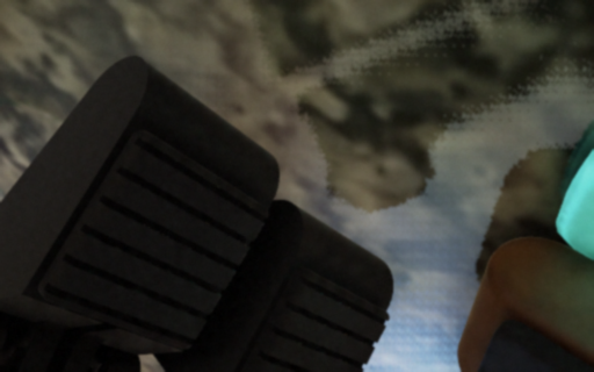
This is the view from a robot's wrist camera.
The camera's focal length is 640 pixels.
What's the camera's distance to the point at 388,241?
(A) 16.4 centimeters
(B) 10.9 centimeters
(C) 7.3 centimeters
(B)
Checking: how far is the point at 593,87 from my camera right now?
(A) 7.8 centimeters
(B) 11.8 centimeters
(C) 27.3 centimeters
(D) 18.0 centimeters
(A)
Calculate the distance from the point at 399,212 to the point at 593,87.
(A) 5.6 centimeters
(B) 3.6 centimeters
(B)
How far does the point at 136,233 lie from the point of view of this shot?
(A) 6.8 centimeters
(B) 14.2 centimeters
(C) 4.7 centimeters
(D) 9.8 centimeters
(A)
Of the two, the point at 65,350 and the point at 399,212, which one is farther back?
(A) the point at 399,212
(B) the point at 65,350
(A)
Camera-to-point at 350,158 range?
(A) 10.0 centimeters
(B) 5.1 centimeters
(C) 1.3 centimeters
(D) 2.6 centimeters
(A)
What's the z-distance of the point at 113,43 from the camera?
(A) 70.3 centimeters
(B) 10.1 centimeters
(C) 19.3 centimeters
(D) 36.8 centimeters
(B)
